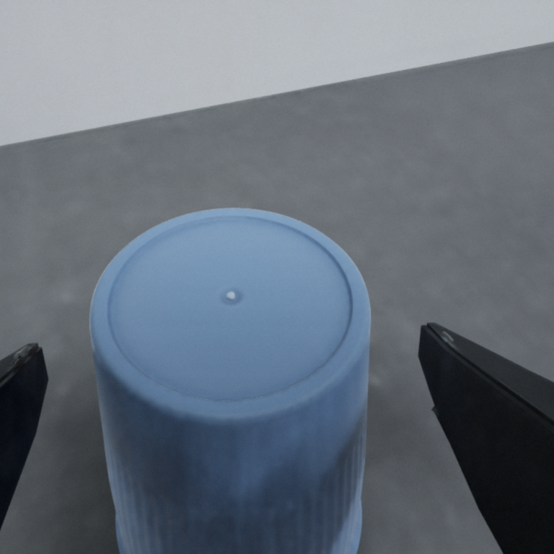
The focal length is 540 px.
Question: Tell me the sideways distance I'd have to cover to line up with pixel (506, 304). Give it in cm. Answer in JSON. Use signs: + is right.
Answer: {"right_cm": 15.6}

Question: Would a 3 centimetres advance of the TCP along its approach vector fall short of pixel (44, 537)? Answer in JSON.
Answer: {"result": true}

Question: Estimate the vertical offset, in the end effector's frame, from the end-effector axis to pixel (44, 537). Give it in cm. Answer in JSON. Use signs: + is down.
Answer: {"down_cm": 11.7}

Question: Is pixel (44, 537) left or right of the robot hand? Answer in JSON.
Answer: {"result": "left"}

Question: Robot, how far are your fingertips from pixel (407, 284), in cm? Answer in JSON.
Answer: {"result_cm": 20.7}

Question: How much further along its pointing direction must the tool tip go to reach the level of pixel (506, 304), in cm? Answer in JSON.
Answer: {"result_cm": 14.8}

